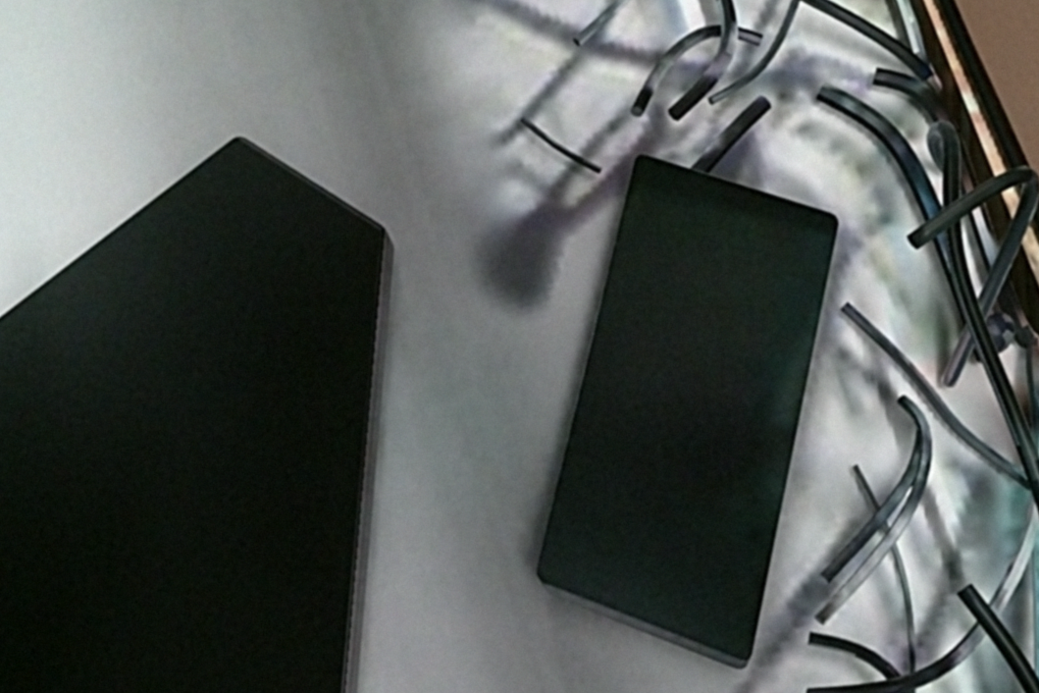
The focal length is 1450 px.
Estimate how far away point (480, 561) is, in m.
0.49
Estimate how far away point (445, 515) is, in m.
0.49
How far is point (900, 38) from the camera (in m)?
0.52
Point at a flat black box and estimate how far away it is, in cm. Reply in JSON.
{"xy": [692, 246], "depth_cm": 47.8}
